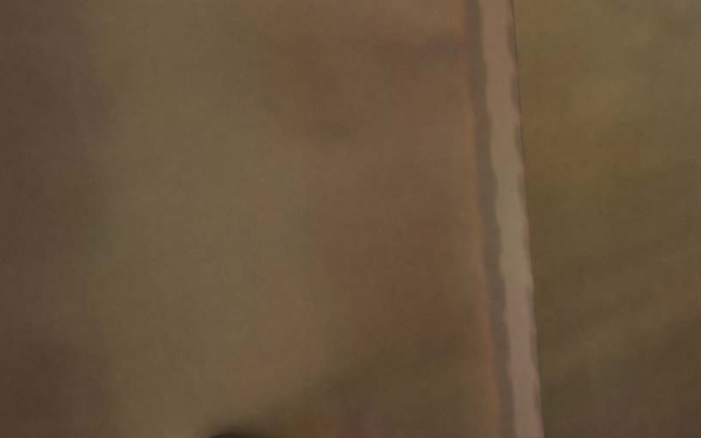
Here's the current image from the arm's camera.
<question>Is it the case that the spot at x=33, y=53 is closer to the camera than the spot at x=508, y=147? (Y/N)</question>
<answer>Y</answer>
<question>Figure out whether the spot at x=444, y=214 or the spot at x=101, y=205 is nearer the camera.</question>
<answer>The spot at x=101, y=205</answer>
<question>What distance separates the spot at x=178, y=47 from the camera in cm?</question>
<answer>Approx. 15.2 cm</answer>
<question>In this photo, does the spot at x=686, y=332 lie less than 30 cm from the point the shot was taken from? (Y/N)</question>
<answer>N</answer>
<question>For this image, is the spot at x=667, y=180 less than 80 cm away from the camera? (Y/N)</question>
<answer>Y</answer>
